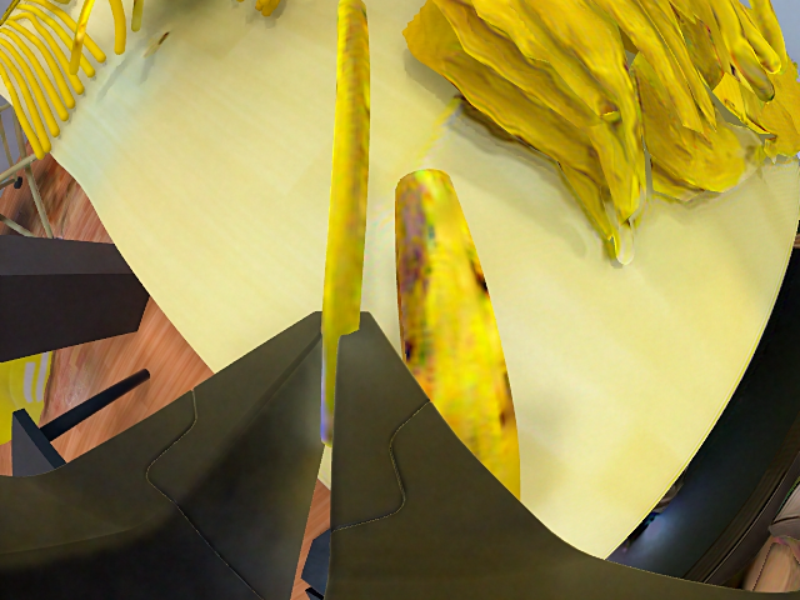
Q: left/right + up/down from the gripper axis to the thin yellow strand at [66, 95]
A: 208 mm left and 98 mm up
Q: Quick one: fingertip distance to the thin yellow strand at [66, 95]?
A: 260 mm
